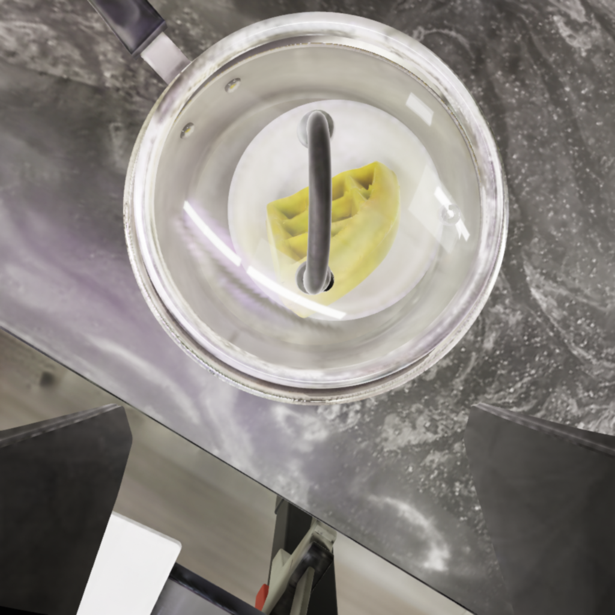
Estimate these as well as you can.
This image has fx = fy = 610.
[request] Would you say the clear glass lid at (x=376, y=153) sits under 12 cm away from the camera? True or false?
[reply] False.
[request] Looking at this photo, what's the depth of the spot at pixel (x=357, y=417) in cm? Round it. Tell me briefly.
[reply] Approximately 39 cm.
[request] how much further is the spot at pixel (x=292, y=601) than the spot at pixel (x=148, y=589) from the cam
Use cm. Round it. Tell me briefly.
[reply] Something like 6 cm.
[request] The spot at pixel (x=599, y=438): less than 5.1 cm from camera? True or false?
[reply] False.
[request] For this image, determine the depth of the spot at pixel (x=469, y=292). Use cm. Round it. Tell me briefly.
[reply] About 28 cm from the camera.
